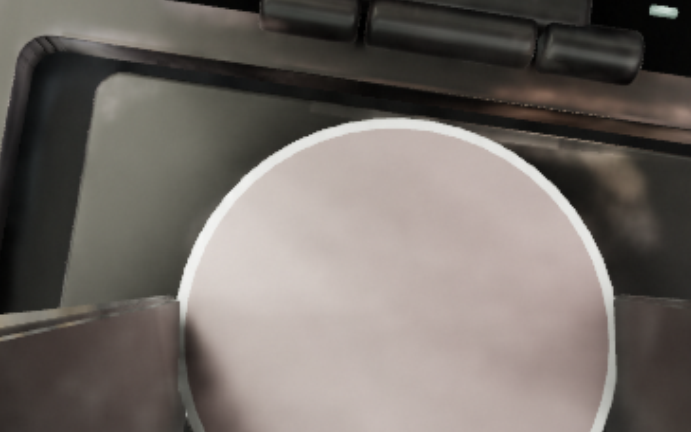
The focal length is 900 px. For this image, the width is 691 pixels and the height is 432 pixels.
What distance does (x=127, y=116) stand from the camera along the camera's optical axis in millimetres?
119

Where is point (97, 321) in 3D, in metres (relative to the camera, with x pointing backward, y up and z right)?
(-0.067, -0.008, -0.019)

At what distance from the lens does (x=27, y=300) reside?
0.121 meters

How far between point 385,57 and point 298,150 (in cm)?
2.3

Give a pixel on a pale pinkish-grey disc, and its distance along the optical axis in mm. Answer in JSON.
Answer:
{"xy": [425, 342], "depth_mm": 101}

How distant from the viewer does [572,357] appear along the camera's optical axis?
102 millimetres

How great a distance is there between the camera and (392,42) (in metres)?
0.118

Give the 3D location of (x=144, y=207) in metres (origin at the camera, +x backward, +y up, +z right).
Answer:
(-0.117, 0.001, -0.026)

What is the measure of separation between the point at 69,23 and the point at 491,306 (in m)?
0.066

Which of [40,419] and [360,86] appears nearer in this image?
[40,419]

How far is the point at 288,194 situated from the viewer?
10.4 centimetres

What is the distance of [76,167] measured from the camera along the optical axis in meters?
0.123

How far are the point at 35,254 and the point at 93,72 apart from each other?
26 mm

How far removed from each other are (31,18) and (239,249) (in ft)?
0.147

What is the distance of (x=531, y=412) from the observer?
10.1 centimetres

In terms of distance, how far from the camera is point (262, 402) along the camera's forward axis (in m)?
0.100
